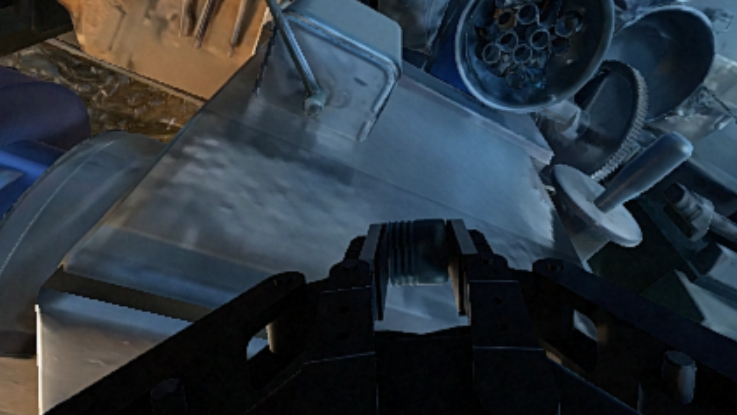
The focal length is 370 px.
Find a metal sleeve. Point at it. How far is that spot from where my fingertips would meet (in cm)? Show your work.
Where the fingertips would meet: pixel (417, 250), depth: about 15.0 cm
Metal sleeve: pixel (428, 258), depth: about 15.0 cm
Forward = object depth - fingertip depth = 15.0 - 15.0 = 0.0 cm
Right of the fingertips: about 0.4 cm
Down from the fingertips: about 0.4 cm
Distance = sqrt(forward^2 + right^2 + down^2) = sqrt(0.0^2 + 0.4^2 + 0.4^2) = 0.6 cm
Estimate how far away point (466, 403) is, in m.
0.062
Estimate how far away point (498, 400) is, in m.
0.052
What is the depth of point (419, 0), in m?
0.421
